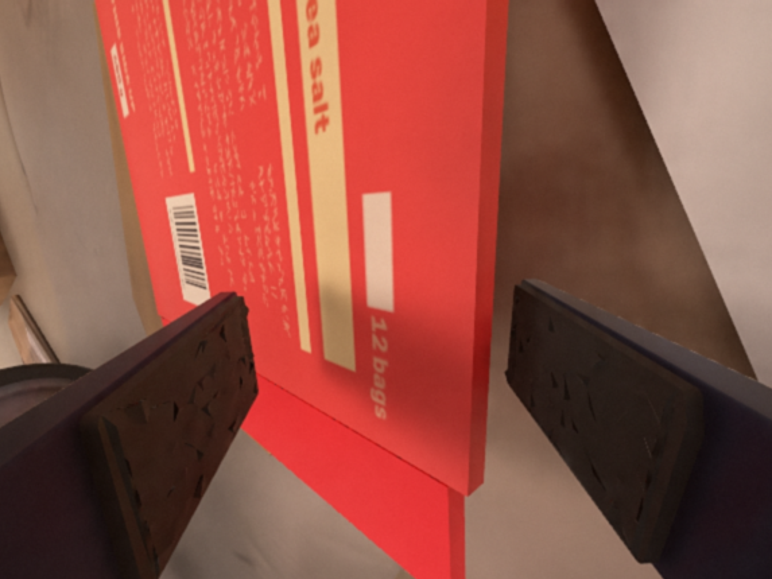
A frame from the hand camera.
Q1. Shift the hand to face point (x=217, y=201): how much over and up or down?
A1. Roughly 56 mm left and 30 mm up.

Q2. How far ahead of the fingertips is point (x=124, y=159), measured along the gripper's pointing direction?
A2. That'd be 193 mm.

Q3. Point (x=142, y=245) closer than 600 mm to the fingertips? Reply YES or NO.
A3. YES

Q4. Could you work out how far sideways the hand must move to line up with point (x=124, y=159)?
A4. 164 mm left, approximately.

